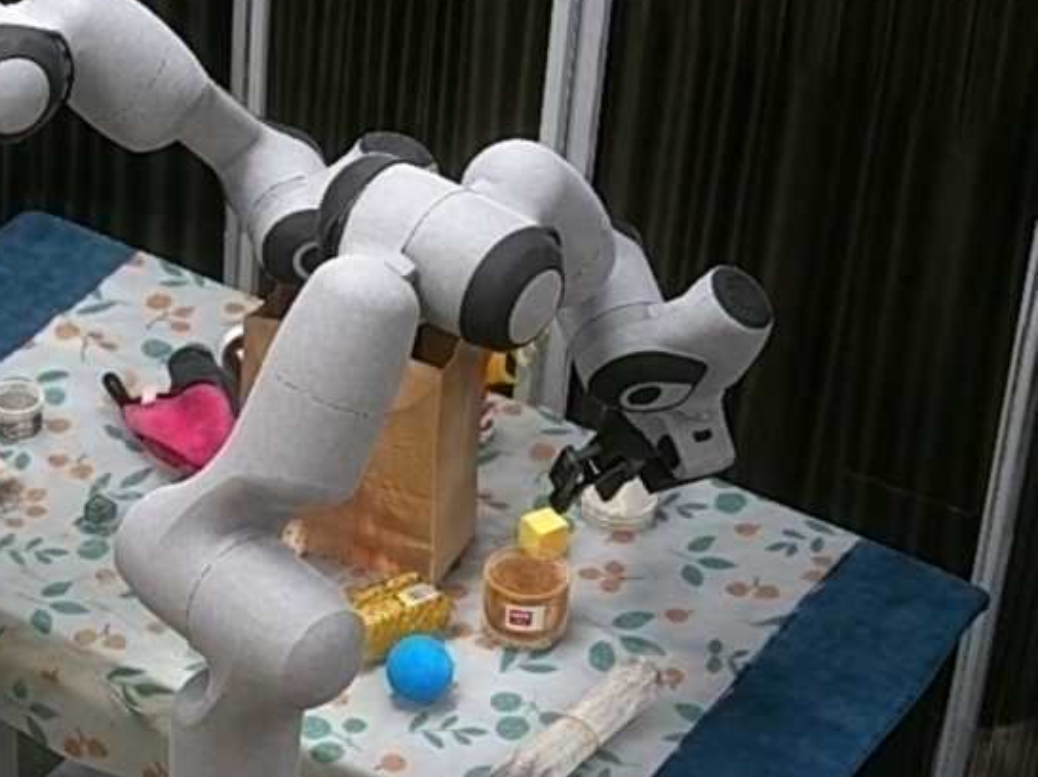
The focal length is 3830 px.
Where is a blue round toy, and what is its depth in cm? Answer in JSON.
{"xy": [415, 662], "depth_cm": 354.0}
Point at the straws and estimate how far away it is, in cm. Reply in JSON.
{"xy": [557, 762], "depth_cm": 345.8}
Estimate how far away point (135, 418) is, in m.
3.889
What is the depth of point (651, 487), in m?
3.541
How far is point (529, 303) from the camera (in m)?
3.047
